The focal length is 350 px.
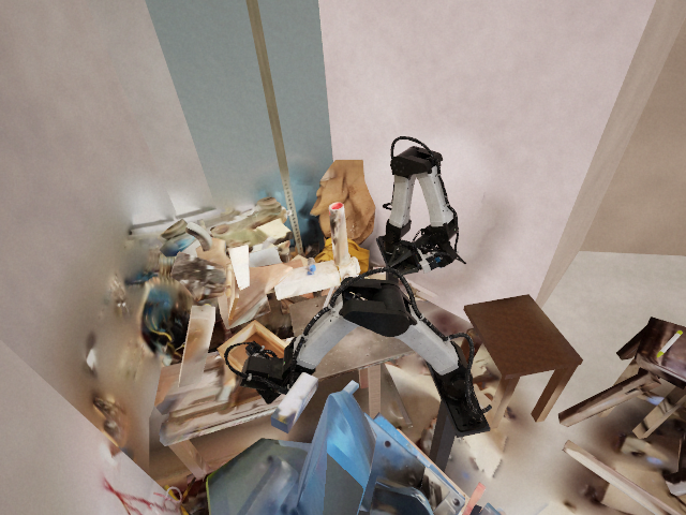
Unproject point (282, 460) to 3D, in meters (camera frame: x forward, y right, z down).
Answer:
(0.524, -0.091, 0.304)

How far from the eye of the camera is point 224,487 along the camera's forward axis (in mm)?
474

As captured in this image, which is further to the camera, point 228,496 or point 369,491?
point 369,491

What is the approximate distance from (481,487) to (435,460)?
512 millimetres

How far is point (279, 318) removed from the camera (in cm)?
162.8

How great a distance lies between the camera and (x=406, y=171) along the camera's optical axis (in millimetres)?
1033

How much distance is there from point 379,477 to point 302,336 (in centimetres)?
28.1

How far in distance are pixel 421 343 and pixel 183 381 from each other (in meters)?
0.732

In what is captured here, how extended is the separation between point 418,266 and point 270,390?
582mm

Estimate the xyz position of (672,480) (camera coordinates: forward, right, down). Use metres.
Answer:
(0.960, 0.906, 0.611)

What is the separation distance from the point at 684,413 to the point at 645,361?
0.567 m

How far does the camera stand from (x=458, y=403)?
2.771ft

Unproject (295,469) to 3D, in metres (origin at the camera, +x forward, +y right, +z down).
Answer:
(0.518, -0.071, 0.314)

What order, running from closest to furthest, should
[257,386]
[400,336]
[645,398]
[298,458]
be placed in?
[298,458], [400,336], [257,386], [645,398]

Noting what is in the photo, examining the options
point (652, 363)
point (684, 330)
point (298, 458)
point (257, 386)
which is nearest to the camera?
point (298, 458)

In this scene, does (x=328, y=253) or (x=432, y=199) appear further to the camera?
(x=328, y=253)

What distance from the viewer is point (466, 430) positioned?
800mm

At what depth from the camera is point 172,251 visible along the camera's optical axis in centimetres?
106.9

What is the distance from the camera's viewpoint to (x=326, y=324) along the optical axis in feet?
2.202

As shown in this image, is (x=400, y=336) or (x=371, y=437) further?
(x=400, y=336)

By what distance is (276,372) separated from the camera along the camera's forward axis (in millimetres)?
766

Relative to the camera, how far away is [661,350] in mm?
898

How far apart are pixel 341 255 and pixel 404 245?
29.0 cm
